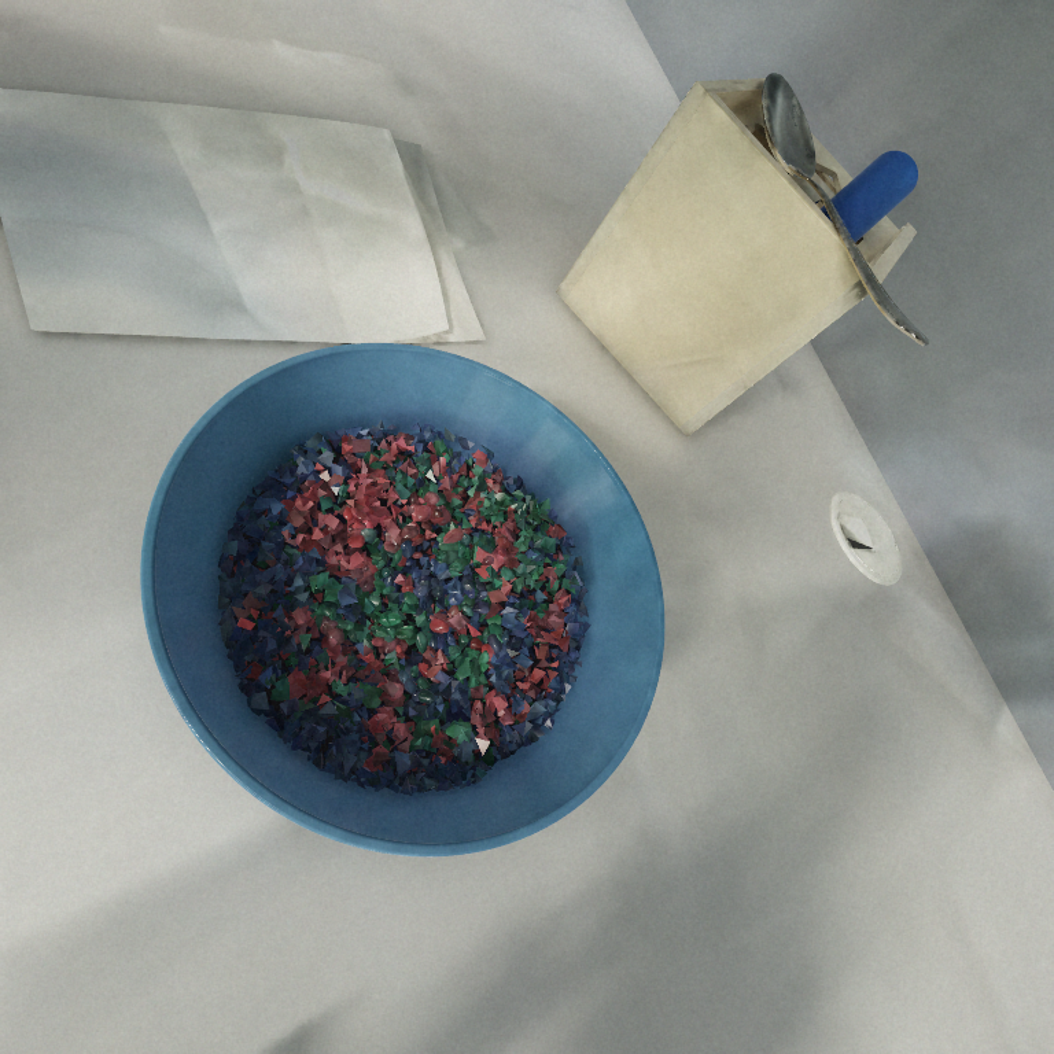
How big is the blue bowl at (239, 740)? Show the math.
Physical size ~ 17.0 cm
Edges: (209, 407), (594, 791)
Size in the image = sqrt((594 - 209)**2 + (791 - 407)**2) = 544 px
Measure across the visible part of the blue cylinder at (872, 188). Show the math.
Physical size ~ 2.8 cm
Edges: (859, 173), (891, 209)
Size in the image = sqrt((891 - 859)**2 + (209 - 173)**2) = 48 px
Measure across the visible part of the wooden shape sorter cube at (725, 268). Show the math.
Physical size ~ 13.9 cm
Edges: (641, 161), (792, 353)
Size in the image = sqrt((792 - 641)**2 + (353 - 161)**2) = 244 px
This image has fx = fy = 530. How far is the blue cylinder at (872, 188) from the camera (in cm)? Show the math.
Depth = focal length * physical size / size in the image = 530 * 2.8 / 48 = 30.9 cm
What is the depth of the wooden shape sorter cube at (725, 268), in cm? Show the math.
Depth = focal length * physical size / size in the image = 530 * 13.9 / 244 = 30.2 cm
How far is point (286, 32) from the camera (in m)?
0.36
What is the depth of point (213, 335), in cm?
24.3
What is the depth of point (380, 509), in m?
0.21
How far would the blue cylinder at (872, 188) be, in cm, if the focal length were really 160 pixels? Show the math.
Depth = focal length * physical size / size in the image = 160 * 2.8 / 48 = 9.3 cm
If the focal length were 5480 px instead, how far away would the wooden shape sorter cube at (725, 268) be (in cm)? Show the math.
Depth = focal length * physical size / size in the image = 5480 * 13.9 / 244 = 312.2 cm
